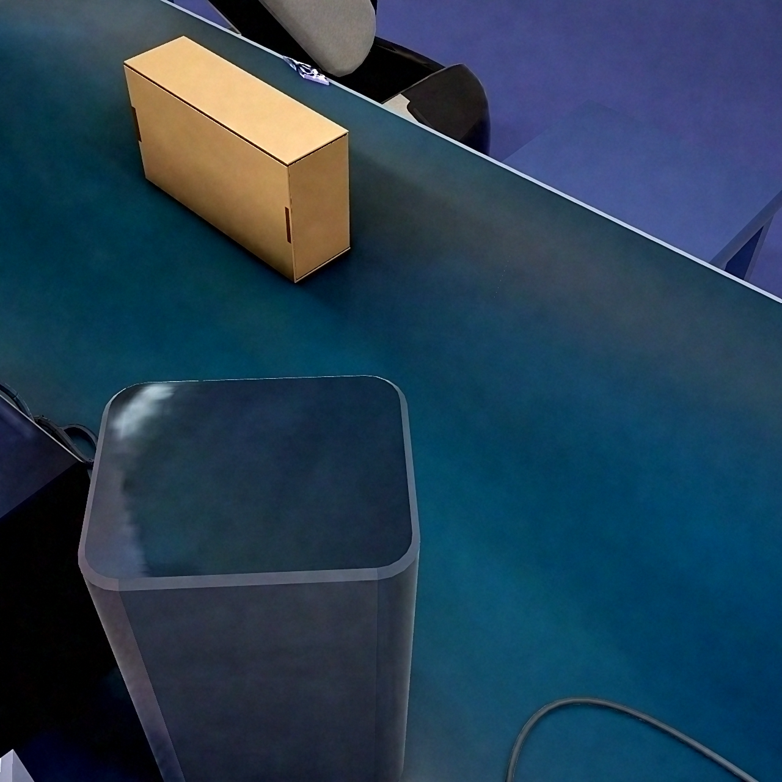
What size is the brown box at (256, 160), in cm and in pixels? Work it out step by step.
Physical span ~ 21.6 cm
Endpoints: (124, 67), (349, 226)
Span in the image = sqrt((349 - 124)**2 + (226 - 67)**2) = 276 px
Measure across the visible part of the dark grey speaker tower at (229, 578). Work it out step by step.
Physical span ~ 11.7 cm
Endpoints: (83, 578), (417, 578)
Span in the image = 417 - 83 = 334 px
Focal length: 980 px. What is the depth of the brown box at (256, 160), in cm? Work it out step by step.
Depth = focal length * physical span / span in the image = 980 * 21.6 / 276 = 76.7 cm
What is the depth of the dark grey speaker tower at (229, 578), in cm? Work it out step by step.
Depth = focal length * physical span / span in the image = 980 * 11.7 / 334 = 34.3 cm
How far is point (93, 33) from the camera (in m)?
1.016
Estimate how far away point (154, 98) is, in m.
0.762
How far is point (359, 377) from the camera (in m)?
0.405
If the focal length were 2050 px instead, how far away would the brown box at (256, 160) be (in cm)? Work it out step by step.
Depth = focal length * physical span / span in the image = 2050 * 21.6 / 276 = 160.4 cm
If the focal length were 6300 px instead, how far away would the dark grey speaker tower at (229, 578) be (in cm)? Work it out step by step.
Depth = focal length * physical span / span in the image = 6300 * 11.7 / 334 = 220.7 cm
